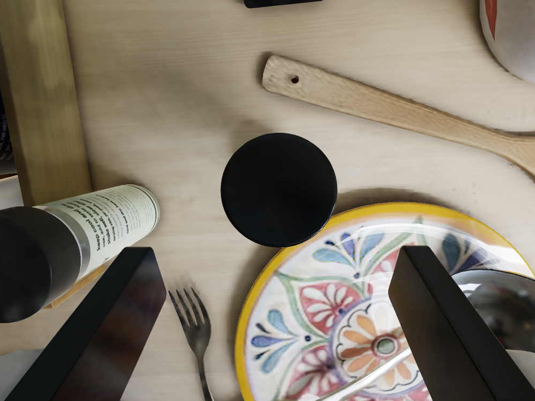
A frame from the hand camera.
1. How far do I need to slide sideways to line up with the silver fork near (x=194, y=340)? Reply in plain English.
The TCP must translate sideways to align with the silver fork near (x=194, y=340), by 79 mm left.
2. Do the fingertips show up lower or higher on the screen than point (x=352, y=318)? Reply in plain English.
The fingertips are higher in the image.
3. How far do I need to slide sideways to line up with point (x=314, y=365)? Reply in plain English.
The TCP must translate sideways to align with point (x=314, y=365), by 30 mm right.
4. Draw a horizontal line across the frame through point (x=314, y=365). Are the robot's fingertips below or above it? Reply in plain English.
In the frame, the robot's fingertips are above point (x=314, y=365).
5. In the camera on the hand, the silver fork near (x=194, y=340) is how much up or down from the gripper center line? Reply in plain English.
For the arm to point straight at the silver fork near (x=194, y=340), its up/down shift in the gripper's own frame is 177 mm down.
